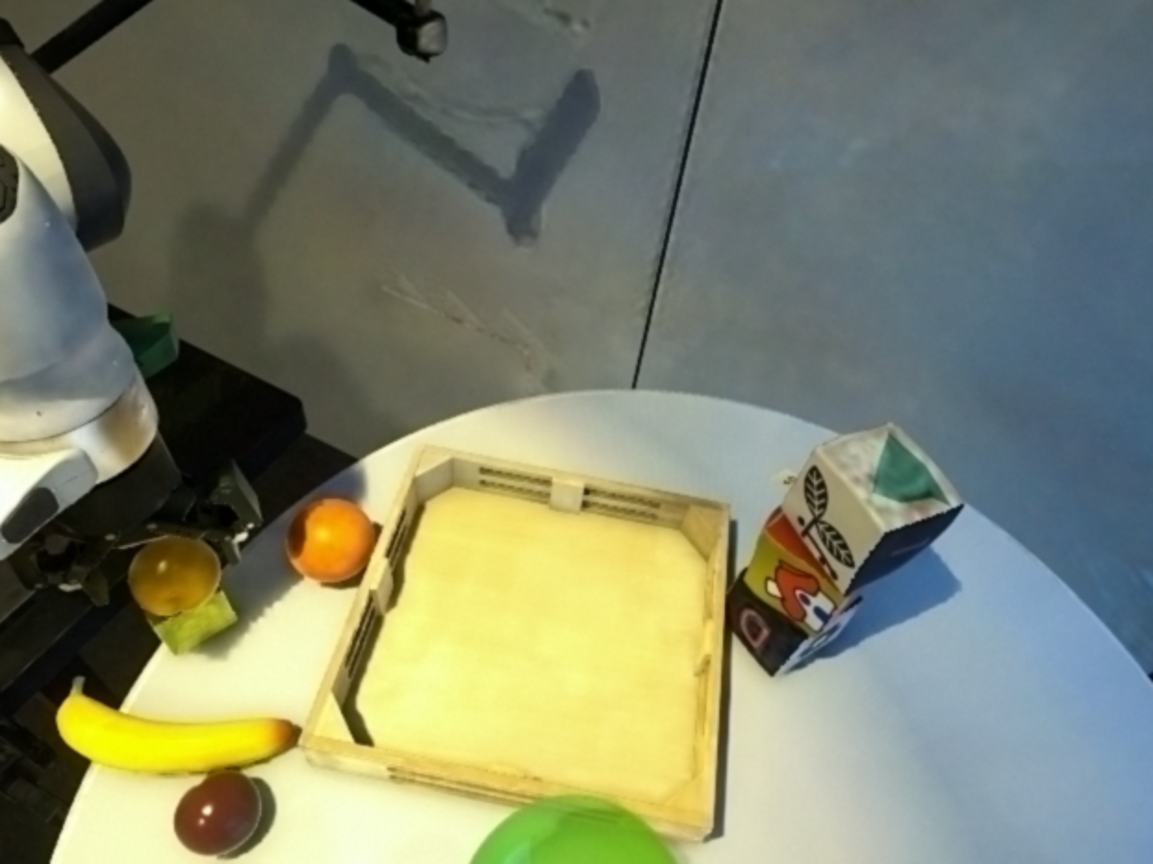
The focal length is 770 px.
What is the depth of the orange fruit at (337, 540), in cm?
62.1
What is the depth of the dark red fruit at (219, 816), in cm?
53.1
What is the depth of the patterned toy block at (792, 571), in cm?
55.5
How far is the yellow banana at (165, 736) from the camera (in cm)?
55.8
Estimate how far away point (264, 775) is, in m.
0.58
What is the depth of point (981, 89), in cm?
83.5
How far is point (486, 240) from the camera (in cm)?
131.7
